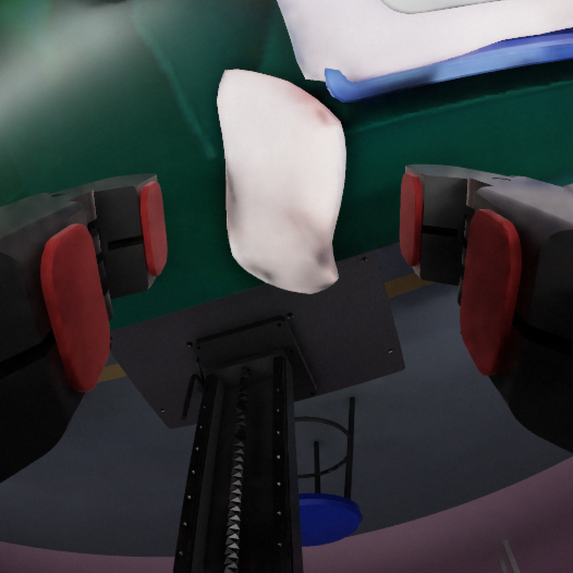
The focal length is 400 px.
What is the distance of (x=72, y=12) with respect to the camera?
15.8 centimetres

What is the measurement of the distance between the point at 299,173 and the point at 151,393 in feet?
2.272

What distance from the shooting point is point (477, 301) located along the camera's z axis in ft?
0.270

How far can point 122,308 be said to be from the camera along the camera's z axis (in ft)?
0.822

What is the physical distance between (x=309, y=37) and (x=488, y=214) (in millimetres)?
110

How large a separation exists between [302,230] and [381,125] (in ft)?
0.232

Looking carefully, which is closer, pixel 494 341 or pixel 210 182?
pixel 494 341

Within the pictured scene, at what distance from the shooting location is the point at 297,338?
2.247 feet

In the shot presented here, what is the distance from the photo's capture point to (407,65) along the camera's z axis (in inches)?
5.68

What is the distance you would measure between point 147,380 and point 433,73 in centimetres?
73.5

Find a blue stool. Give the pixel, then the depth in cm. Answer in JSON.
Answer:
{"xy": [329, 525], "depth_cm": 95.4}

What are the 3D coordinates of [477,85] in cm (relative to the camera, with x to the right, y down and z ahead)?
(10.5, -10.9, 18.1)

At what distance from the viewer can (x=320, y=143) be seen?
0.587 feet

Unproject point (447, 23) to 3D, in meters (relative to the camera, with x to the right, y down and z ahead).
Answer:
(0.066, -0.107, 0.129)

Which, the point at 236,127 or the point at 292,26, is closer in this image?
the point at 292,26

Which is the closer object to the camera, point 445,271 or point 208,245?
point 445,271

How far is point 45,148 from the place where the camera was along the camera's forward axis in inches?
7.71

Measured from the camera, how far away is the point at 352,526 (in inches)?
38.19
